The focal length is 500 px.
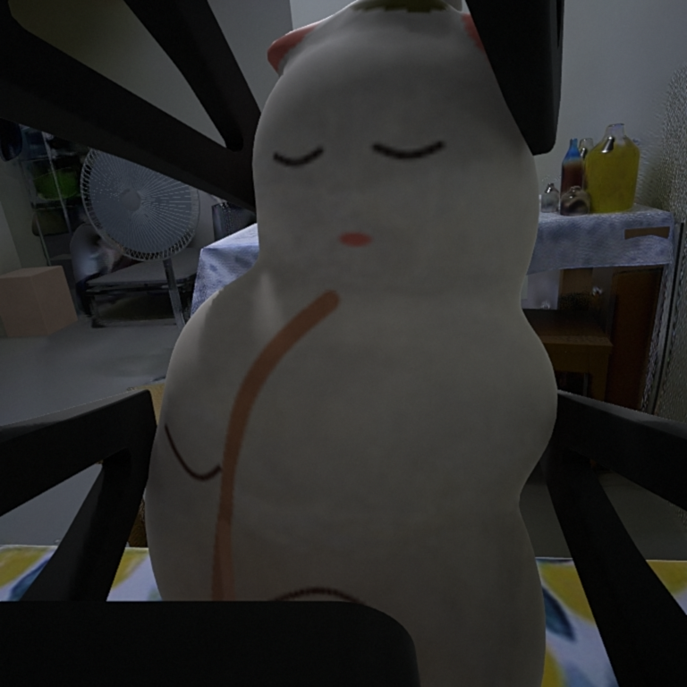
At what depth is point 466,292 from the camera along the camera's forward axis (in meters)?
0.09

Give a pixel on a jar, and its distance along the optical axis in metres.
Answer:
(579, 198), 1.284 metres

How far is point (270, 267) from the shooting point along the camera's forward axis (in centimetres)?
10.2

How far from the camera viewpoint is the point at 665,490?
7.1 centimetres

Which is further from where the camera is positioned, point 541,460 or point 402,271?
point 541,460

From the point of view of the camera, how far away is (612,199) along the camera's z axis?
1.29m

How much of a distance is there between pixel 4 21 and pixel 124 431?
7.1 centimetres

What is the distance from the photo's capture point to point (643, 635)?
0.08 metres

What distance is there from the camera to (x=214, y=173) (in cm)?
10.6

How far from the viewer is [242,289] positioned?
100mm

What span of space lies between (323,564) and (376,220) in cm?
6.2

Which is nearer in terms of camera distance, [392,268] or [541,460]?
[392,268]

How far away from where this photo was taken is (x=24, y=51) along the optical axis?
0.254 ft

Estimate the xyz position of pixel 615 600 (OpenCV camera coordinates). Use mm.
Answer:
(46, 43, 85)

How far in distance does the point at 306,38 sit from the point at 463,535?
3.74 inches

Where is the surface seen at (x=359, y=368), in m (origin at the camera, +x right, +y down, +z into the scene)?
(0.003, 0.004, 0.085)

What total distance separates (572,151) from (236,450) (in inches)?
58.80
